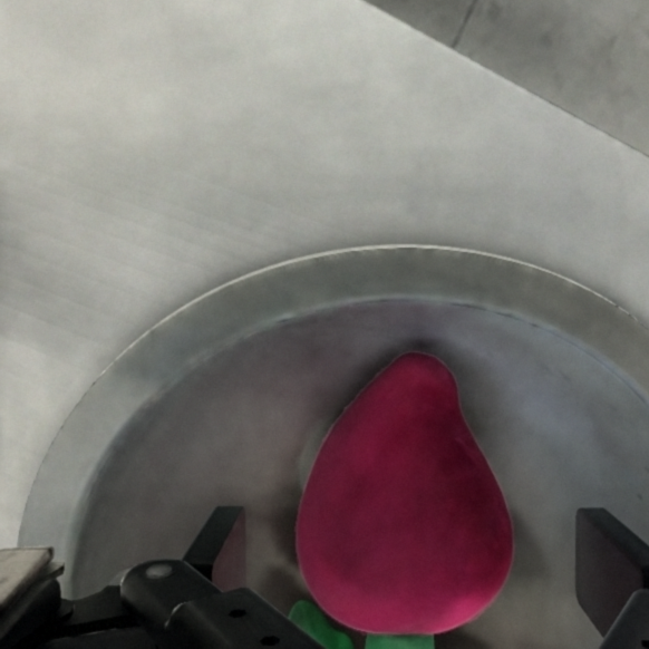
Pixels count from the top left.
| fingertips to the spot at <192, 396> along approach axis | 0.5 centimetres |
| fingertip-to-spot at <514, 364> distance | 5.3 centimetres |
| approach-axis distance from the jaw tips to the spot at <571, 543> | 3.0 centimetres |
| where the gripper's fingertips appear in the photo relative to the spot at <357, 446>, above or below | below |
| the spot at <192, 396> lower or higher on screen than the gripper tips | higher |
